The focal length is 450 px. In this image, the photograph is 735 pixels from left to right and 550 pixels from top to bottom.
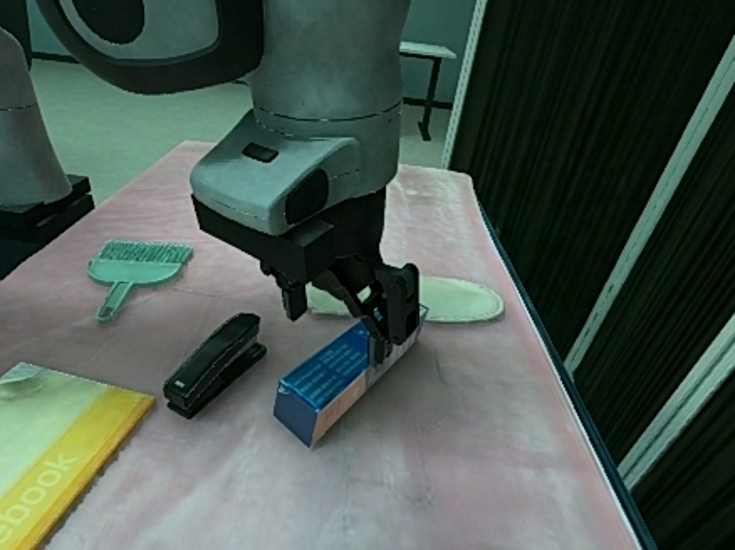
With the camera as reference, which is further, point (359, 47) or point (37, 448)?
point (37, 448)

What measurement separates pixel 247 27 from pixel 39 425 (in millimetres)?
380

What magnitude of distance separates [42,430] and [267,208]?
328mm

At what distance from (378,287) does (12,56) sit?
2.165ft

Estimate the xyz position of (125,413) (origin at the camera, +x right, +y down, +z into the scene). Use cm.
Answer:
(-22.7, 13.0, 39.7)

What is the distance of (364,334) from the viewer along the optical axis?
1.565ft

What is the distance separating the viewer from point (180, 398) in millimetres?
392

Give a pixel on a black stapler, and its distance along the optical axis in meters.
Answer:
(203, 366), 0.414 meters

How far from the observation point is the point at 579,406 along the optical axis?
498 mm

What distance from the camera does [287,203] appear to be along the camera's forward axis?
225 millimetres

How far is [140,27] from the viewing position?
0.200 metres

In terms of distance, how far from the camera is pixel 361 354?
0.448 m

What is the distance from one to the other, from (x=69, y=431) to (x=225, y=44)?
13.99 inches

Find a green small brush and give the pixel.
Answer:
[166, 255]

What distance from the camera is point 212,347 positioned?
43.0 centimetres

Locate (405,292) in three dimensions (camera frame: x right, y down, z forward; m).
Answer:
(0.025, 0.013, 0.306)

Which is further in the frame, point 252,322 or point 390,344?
point 252,322

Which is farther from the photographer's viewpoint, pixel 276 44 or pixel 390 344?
pixel 390 344

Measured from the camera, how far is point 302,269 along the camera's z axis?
0.238m
